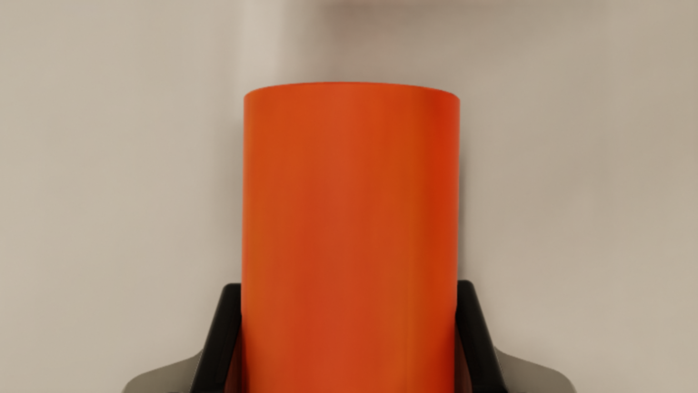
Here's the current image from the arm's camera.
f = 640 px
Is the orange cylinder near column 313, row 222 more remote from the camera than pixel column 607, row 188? No
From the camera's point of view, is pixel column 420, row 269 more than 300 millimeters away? No
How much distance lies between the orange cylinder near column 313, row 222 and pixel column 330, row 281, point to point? 11 millimeters
